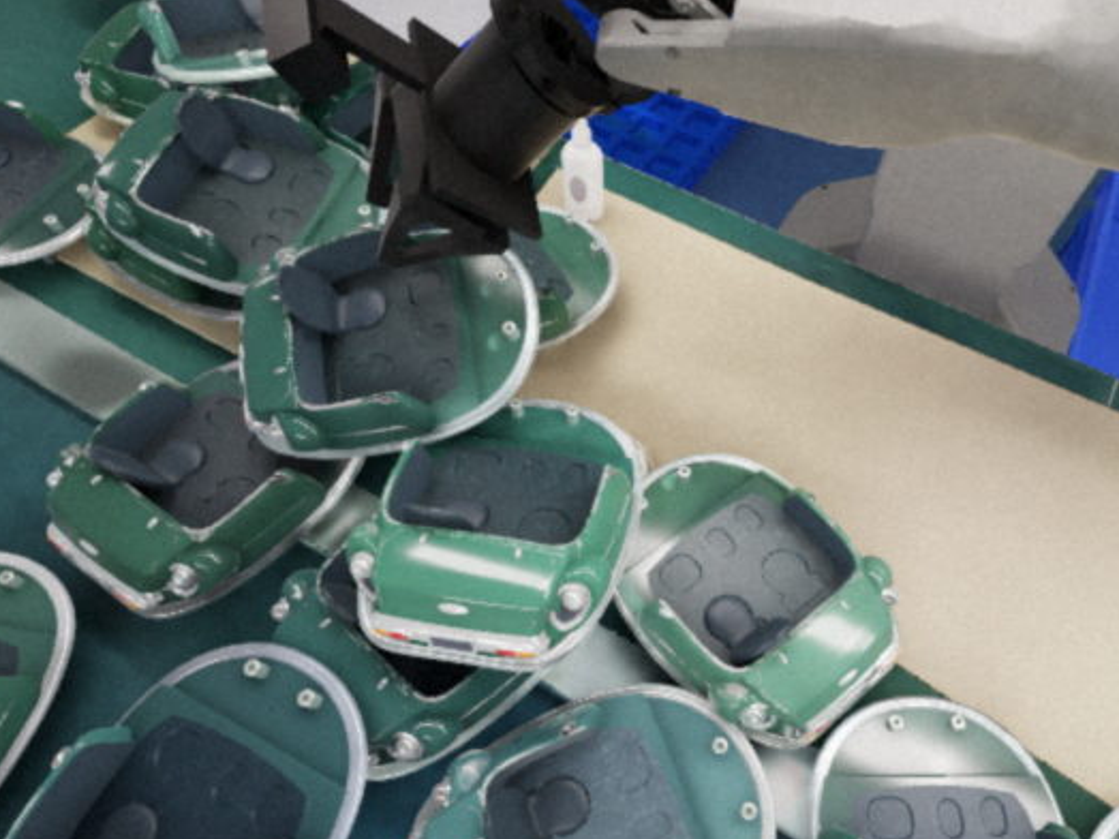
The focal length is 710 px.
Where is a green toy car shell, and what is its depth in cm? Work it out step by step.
Location: (443, 343)
Edge pixels: (237, 349), (539, 326)
Span in the image = √((539 - 237)² + (349 - 326)²) = 303 px
Physical span ≈ 18.1 cm
Distance from the camera = focal length · physical span / span in the image = 710 · 18.1 / 303 = 42.4 cm
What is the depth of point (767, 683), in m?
0.39
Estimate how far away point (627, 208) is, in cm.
63.4
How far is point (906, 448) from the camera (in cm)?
53.8
